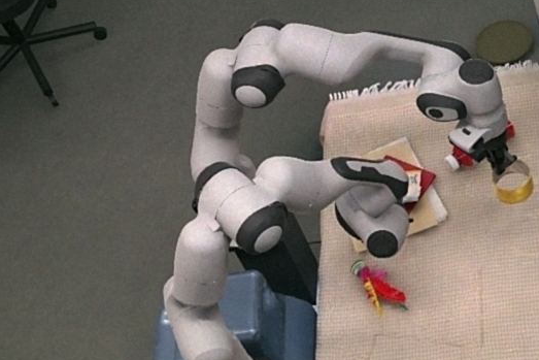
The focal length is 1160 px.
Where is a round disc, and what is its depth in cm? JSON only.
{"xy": [505, 37], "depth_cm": 413.2}
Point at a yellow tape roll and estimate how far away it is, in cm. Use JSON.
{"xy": [521, 196], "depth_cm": 260.8}
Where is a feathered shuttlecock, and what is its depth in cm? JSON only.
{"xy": [362, 271], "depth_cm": 284.1}
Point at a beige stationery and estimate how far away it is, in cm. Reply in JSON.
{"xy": [431, 201], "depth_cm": 292.3}
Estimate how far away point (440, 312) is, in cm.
274.2
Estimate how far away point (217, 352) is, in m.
2.408
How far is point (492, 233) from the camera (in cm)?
282.6
